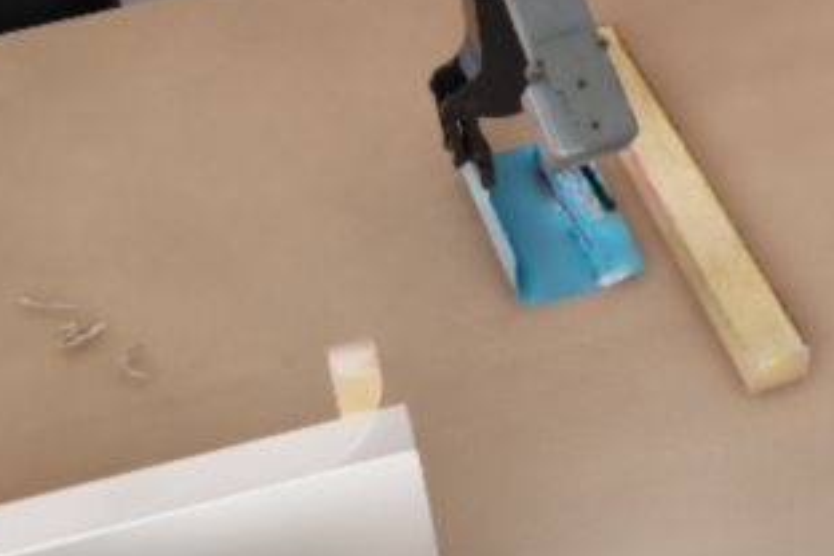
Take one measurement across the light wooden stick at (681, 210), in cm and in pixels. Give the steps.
Real size ≈ 4.0 cm
Opposite edges: (658, 224), (716, 191)
Apparent size = √((716 − 658)² + (224 − 191)²) = 67 px
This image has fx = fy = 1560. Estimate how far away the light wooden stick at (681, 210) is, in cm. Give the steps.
Depth = focal length × real size ÷ apparent size = 1560 × 4.0 ÷ 67 = 93.1 cm
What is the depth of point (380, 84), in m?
1.01
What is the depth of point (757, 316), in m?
0.85
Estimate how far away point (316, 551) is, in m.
0.61
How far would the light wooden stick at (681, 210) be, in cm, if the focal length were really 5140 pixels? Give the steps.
Depth = focal length × real size ÷ apparent size = 5140 × 4.0 ÷ 67 = 306.9 cm
